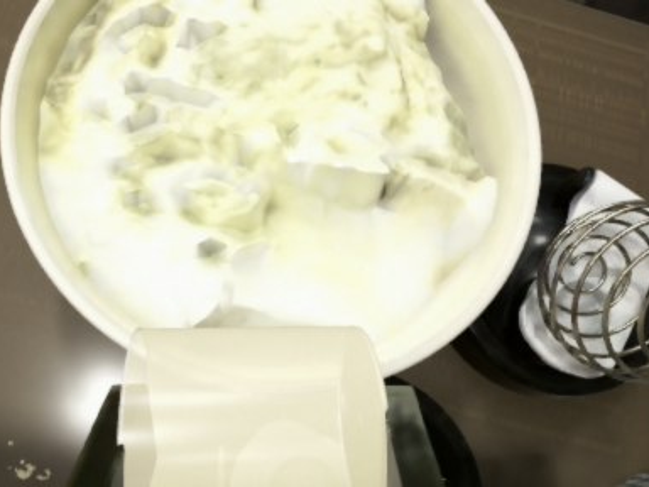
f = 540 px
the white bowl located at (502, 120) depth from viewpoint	19 centimeters
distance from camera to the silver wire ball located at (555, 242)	17 centimeters
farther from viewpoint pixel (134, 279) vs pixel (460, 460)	Pixel (460, 460)
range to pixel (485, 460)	22 centimeters
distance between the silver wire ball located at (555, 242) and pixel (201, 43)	13 centimeters
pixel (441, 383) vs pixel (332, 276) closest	Pixel (332, 276)
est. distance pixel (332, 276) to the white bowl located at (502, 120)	8 centimeters
